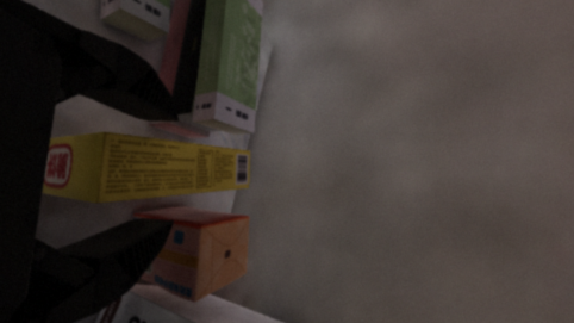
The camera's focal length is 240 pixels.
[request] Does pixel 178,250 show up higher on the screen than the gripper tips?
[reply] No.
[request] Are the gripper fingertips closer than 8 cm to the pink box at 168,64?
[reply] No
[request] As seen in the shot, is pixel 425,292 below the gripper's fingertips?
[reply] Yes.
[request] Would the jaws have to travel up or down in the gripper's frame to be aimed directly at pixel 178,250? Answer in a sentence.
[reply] To aim directly at pixel 178,250, the end effector must shift, in its own frame, down.
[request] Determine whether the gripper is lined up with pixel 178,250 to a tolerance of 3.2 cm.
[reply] No
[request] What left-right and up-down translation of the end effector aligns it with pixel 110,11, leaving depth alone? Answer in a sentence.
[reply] I'd say 9 cm to the left and 16 cm up.
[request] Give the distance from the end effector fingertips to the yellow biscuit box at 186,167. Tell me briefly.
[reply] About 2 cm.
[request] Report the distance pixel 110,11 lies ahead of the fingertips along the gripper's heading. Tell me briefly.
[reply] Estimated 3 cm.
